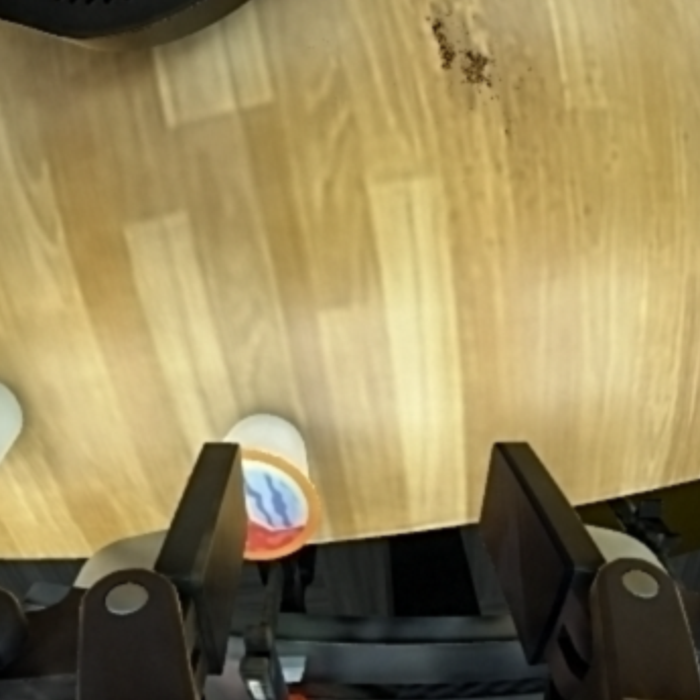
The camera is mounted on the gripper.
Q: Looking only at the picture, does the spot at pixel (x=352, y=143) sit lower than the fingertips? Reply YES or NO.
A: NO
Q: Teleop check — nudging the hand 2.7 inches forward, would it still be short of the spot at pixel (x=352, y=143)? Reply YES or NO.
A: YES
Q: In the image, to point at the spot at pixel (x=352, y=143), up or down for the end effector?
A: up
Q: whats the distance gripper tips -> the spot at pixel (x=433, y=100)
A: 5.5 inches
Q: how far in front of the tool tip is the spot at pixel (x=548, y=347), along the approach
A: 4.1 inches
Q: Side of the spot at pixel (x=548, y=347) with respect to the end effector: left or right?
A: right
